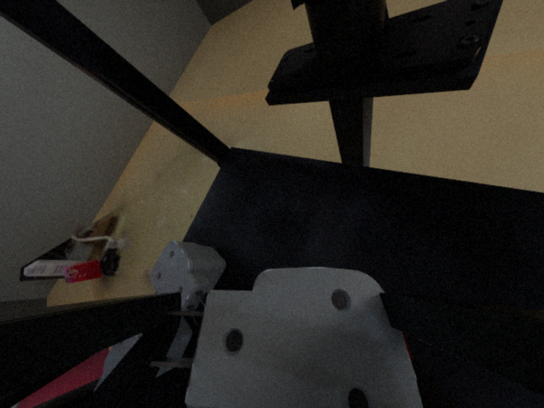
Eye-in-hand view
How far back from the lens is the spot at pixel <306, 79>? approx. 0.191 m
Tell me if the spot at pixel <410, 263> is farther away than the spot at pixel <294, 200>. no
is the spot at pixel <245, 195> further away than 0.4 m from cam no
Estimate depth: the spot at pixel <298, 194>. approx. 0.157 m
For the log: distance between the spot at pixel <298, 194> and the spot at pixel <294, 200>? approx. 0.007 m
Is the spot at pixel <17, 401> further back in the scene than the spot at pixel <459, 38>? yes
